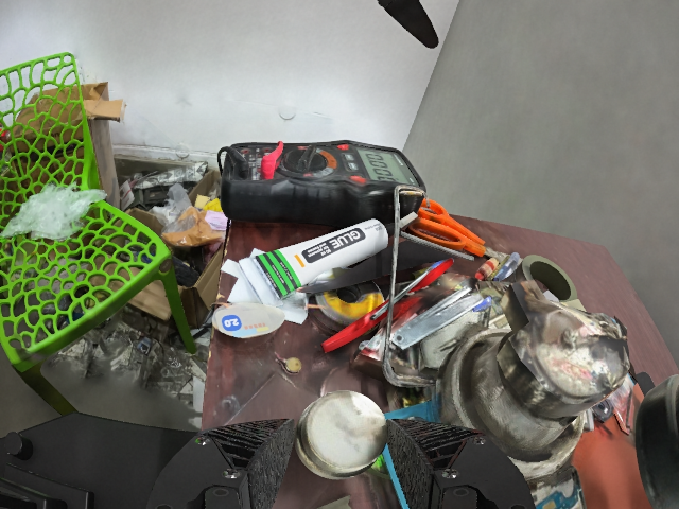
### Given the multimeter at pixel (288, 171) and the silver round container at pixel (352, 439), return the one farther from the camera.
The multimeter is more distant.

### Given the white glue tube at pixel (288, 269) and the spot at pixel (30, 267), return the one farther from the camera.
The spot at pixel (30, 267) is more distant.

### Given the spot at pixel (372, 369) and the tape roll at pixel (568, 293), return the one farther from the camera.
The tape roll at pixel (568, 293) is more distant.

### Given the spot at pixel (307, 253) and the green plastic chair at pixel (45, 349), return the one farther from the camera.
The green plastic chair at pixel (45, 349) is more distant.

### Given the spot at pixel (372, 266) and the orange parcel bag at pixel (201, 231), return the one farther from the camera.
The orange parcel bag at pixel (201, 231) is more distant.

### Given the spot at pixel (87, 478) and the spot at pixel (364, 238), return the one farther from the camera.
The spot at pixel (87, 478) is more distant.

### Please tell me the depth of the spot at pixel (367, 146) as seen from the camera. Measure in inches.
Around 13 in.

